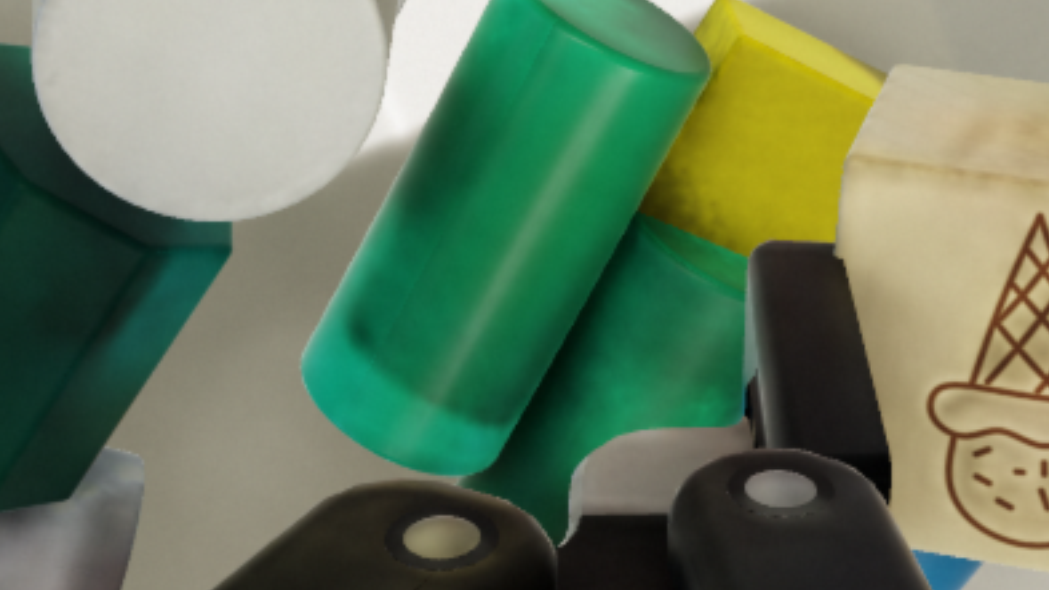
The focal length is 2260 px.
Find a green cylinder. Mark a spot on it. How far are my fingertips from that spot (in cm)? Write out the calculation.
Where the fingertips would meet: pixel (1023, 355), depth: about 17.1 cm
Green cylinder: pixel (535, 68), depth: about 27.4 cm
Ahead = object depth - fingertip depth = 27.4 - 17.1 = 10.3 cm
Right of the fingertips: about -4.2 cm
Down from the fingertips: about -1.9 cm
Total distance = sqrt(ahead^2 + right^2 + down^2) = sqrt(10.3^2 + (-4.2)^2 + (-1.9)^2) = 11.3 cm
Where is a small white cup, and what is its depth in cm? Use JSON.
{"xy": [252, 92], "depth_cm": 24.5}
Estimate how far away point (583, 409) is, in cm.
29.6
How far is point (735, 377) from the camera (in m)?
0.295
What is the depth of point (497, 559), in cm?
11.6
